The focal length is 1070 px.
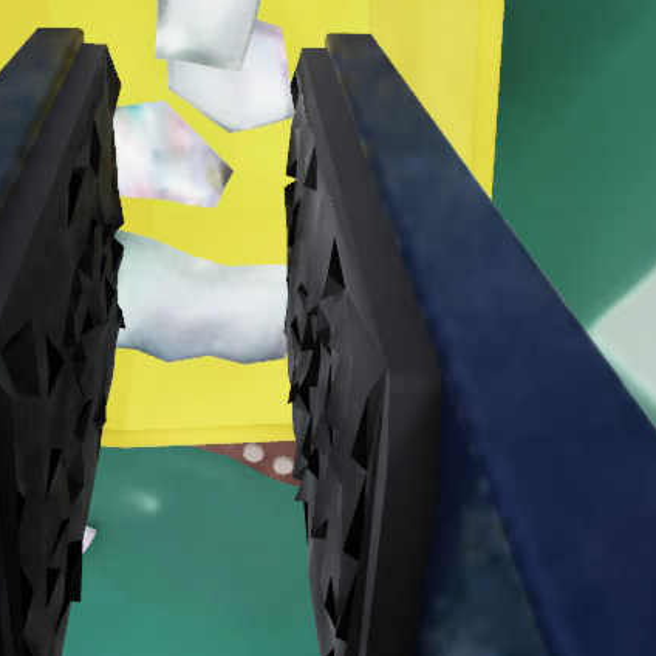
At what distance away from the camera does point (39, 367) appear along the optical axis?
0.160 ft

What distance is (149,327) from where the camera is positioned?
0.294ft

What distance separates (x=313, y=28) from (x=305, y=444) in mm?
90

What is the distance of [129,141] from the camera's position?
0.14 m

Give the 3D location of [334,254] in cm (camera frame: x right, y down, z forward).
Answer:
(0.0, -0.4, 5.4)

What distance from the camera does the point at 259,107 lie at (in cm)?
14.4

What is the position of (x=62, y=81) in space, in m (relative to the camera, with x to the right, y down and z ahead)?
(-0.018, -0.017, 0.071)

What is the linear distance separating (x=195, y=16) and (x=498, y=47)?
0.05m

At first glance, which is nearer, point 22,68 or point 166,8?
point 22,68

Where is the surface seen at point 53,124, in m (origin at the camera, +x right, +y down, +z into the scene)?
(-0.016, -0.012, 0.063)

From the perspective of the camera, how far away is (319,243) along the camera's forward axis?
0.200 feet

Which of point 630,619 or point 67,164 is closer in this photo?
point 630,619

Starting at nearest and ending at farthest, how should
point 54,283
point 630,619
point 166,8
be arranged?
point 630,619 < point 54,283 < point 166,8

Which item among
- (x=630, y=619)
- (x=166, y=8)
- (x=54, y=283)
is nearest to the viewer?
(x=630, y=619)

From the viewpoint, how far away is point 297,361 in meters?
0.08

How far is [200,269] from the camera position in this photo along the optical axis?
0.09m

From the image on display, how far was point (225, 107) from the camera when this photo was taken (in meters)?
0.14

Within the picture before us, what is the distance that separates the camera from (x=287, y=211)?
86mm

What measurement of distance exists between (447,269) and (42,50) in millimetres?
42
